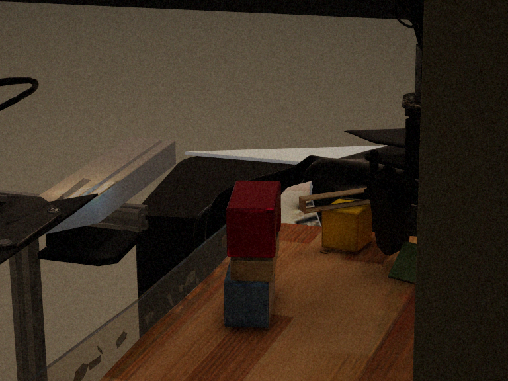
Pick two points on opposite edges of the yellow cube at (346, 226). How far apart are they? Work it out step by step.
Actual size: about 3.1 cm
Endpoints: (346, 207), (346, 251)
Apparent size = 251 - 207 = 44 px
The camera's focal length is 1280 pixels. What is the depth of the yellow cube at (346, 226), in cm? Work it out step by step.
Distance from the camera = focal length * actual size / apparent size = 1280 * 3.1 / 44 = 90.2 cm
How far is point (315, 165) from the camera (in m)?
1.104
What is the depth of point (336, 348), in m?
0.747
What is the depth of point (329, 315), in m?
0.794
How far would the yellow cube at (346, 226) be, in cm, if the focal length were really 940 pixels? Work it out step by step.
Distance from the camera = focal length * actual size / apparent size = 940 * 3.1 / 44 = 66.2 cm
